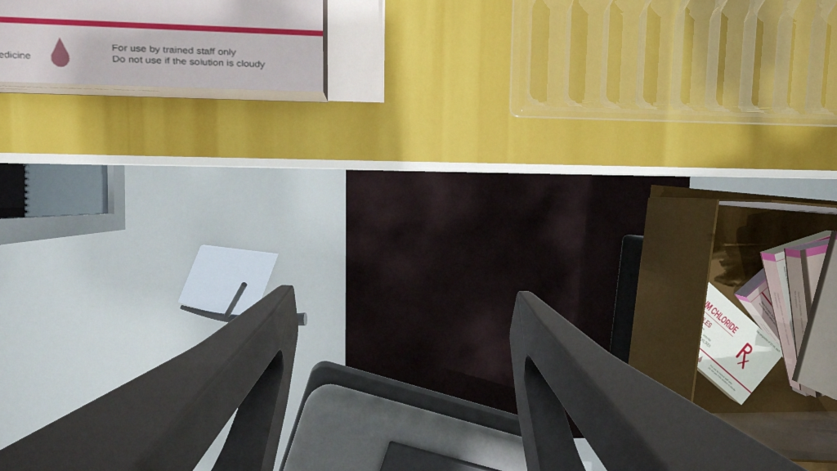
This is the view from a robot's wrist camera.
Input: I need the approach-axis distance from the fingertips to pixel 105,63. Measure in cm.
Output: 12.2 cm.
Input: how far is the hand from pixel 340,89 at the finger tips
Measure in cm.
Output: 15.3 cm.
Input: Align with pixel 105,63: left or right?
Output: Left.
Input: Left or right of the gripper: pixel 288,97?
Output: Left.
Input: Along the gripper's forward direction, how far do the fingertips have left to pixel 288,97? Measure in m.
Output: 0.136 m.
